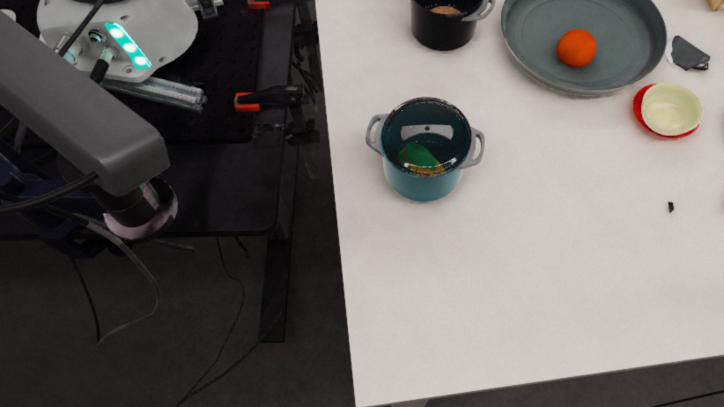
need width of the pale yellow-green bowl at pixel (675, 103)
[inches] Reply in plain English. In reality, the pale yellow-green bowl at pixel (675, 103) is 3.4in wide.
Guess how far the black pot at pixel (446, 30) is from the lens. [inches] Reply in plain English. The camera sees the black pot at pixel (446, 30) at a depth of 29.5in.
How far away from the viewer does the pale yellow-green bowl at pixel (675, 103) sit (inches)? Reply in plain English. The distance between the lens and the pale yellow-green bowl at pixel (675, 103) is 28.9in.
Depth of the teal pot at pixel (431, 185) from the viewer (inches)? Reply in plain English. The teal pot at pixel (431, 185) is at a depth of 24.7in.
